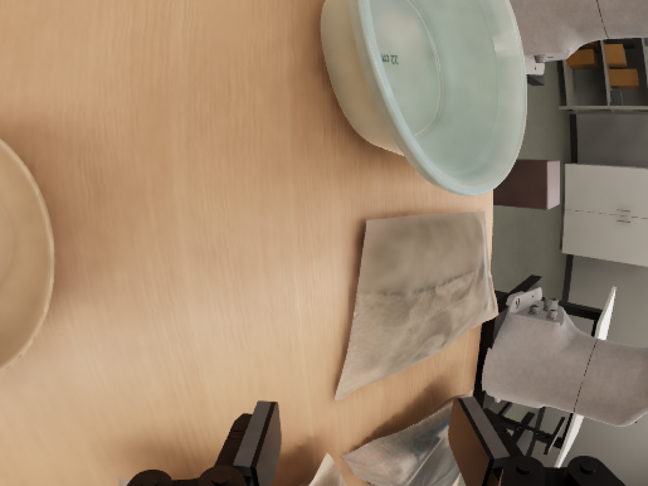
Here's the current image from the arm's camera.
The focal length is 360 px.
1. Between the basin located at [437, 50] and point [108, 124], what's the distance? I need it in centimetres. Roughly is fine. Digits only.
29
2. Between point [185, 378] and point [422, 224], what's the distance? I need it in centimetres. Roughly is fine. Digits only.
22
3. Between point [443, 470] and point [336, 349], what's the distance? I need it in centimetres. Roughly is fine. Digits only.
26
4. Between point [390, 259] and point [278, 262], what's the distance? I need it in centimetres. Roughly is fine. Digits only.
9
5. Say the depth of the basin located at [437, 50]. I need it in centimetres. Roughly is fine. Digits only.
31
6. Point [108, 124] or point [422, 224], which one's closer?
point [108, 124]
